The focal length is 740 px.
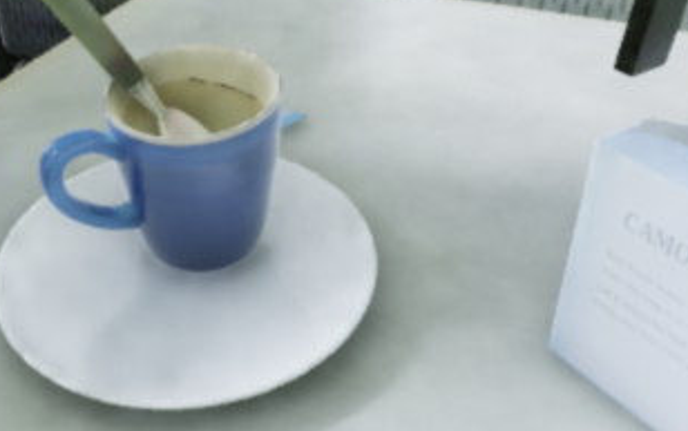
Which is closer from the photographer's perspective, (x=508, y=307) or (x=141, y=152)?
(x=141, y=152)

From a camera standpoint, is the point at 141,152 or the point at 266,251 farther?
the point at 266,251

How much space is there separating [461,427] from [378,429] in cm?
2.6

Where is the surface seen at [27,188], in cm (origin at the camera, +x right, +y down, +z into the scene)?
(-14.4, -1.2, 32.3)

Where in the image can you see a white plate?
(119, 347)

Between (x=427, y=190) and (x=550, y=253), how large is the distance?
60mm

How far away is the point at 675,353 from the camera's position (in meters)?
0.233

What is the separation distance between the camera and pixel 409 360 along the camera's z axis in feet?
0.866

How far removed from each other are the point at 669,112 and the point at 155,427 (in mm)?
326

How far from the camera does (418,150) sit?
373mm

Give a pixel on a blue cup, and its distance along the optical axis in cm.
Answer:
[235,170], 24.4 cm

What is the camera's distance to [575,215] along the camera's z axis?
0.339 meters

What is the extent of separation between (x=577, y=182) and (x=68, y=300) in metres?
0.235

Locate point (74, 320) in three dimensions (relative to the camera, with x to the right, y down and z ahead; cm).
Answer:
(-9.4, 3.7, 25.3)

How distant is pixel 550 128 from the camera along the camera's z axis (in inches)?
15.73

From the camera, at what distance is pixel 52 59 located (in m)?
0.428

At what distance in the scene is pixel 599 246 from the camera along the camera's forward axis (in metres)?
0.240

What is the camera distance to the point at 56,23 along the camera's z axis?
74.1 cm

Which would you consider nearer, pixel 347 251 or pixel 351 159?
pixel 347 251
